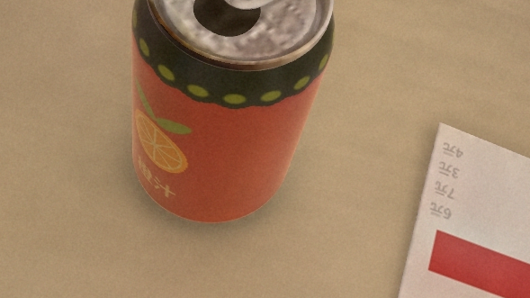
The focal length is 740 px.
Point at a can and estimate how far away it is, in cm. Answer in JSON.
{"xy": [245, 79], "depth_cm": 21.1}
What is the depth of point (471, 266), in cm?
31.0
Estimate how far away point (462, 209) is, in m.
0.323
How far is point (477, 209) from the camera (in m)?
0.325
